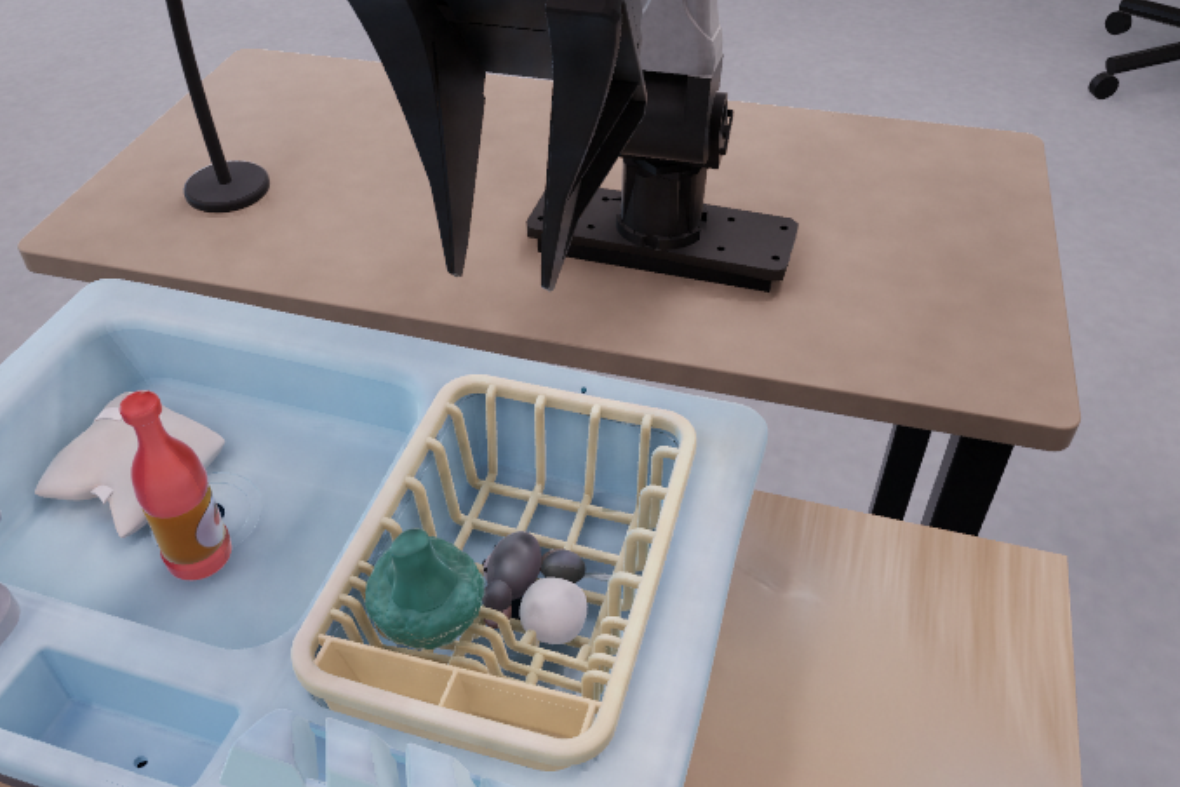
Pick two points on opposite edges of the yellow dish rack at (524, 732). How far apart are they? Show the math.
Physical size ≈ 13.0 cm
Edge pixels: (363, 520), (652, 605)
Size in pixels = √((652 - 363)² + (605 - 520)²) = 301 px
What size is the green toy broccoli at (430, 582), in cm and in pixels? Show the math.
Physical size ≈ 4.6 cm
Edge pixels: (400, 643), (450, 543)
Size in pixels = √((450 - 400)² + (643 - 543)²) = 112 px
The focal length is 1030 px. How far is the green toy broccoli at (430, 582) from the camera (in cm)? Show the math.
Distance = focal length × physical size / size in pixels = 1030 × 4.6 / 112 = 42.3 cm
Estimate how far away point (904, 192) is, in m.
0.85
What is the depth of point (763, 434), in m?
0.49
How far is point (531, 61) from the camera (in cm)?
37.1
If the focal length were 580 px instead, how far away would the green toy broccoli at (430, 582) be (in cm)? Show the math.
Distance = focal length × physical size / size in pixels = 580 × 4.6 / 112 = 23.8 cm
